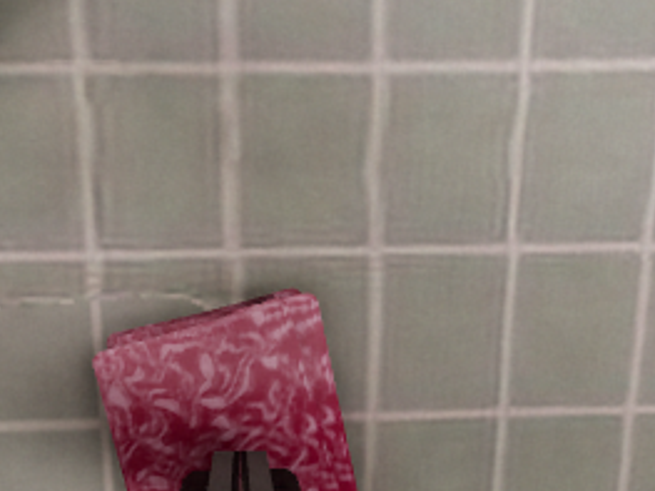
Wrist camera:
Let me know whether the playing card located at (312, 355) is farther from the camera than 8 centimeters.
Yes.
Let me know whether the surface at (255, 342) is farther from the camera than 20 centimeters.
No.
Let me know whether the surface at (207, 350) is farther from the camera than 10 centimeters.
Yes.
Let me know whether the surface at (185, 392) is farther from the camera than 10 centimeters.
Yes.
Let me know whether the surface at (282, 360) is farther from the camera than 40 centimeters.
No.
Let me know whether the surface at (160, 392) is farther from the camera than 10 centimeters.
Yes.
